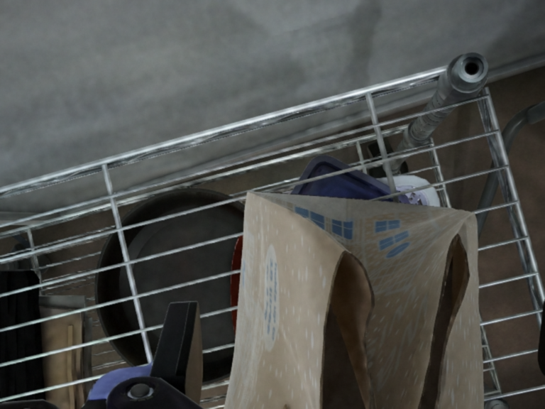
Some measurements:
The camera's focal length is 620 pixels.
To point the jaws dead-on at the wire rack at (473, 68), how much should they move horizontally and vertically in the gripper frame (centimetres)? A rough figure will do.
15 centimeters to the right / 4 centimeters up
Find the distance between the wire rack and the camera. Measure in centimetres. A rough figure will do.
approx. 50 centimeters
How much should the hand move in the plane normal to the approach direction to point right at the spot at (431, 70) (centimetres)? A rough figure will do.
12 centimeters to the right / 4 centimeters up
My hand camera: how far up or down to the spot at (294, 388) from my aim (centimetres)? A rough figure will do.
6 centimeters down
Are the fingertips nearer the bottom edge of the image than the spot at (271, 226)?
yes
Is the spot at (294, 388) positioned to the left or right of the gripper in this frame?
left
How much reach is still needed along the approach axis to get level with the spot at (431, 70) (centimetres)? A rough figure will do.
approx. 37 centimeters
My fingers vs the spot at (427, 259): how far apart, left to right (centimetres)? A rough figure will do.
6 centimeters to the right
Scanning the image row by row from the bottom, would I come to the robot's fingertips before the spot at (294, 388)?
no
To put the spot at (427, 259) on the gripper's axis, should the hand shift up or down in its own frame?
down
